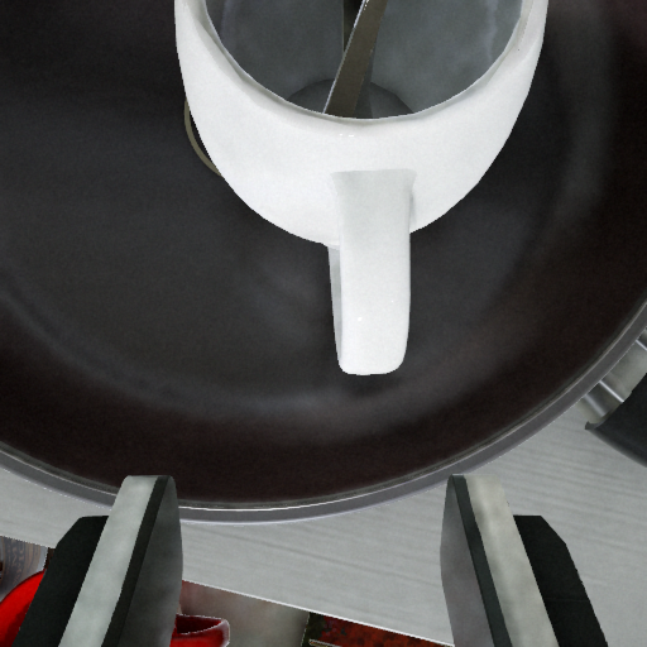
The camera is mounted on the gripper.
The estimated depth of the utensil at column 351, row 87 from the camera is 21.4cm.
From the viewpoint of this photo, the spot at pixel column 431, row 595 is 25.6cm away.
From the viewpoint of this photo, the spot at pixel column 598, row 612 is 25.5cm away.
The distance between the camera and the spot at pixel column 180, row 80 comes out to 28.8cm.
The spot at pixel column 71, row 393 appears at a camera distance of 25.3cm.
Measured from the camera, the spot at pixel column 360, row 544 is 25.9cm away.
